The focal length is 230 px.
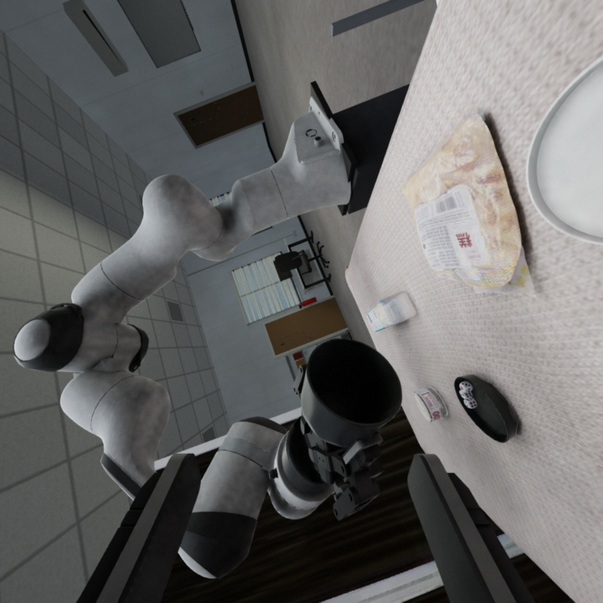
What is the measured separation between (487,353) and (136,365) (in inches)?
25.62

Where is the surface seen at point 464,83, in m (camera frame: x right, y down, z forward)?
(0.128, -0.171, 0.179)

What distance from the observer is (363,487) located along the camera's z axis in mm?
184

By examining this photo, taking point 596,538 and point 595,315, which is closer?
point 595,315

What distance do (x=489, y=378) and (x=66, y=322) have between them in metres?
0.65

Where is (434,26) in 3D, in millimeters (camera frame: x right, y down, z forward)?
(108, -222, 185)

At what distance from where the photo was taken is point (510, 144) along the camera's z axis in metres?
0.17

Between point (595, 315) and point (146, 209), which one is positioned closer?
point (595, 315)

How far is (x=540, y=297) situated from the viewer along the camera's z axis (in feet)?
0.61

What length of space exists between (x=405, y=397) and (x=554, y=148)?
2.389 feet

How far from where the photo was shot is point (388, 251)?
0.42 m

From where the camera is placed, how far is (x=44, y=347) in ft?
1.21

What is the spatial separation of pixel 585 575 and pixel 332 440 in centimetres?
35.9

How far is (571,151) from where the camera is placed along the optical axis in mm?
74

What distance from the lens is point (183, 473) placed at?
0.08 m

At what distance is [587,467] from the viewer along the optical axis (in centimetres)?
20.0

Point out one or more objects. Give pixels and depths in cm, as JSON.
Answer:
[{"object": "clear plastic bottle", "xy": [391, 311], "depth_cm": 40.2}, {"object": "black round tray", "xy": [491, 416], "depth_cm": 29.5}, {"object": "black round container", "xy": [351, 404], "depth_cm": 22.8}, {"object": "small round jar", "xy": [430, 410], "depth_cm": 43.3}]

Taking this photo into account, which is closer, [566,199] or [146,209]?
[566,199]
